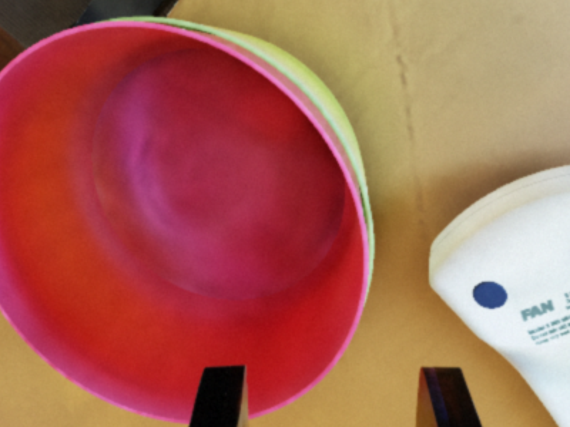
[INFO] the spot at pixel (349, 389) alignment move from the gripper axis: Right by 1 cm / down by 8 cm.
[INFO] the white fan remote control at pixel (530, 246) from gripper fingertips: 8 cm.
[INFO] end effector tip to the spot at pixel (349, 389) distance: 14 cm.
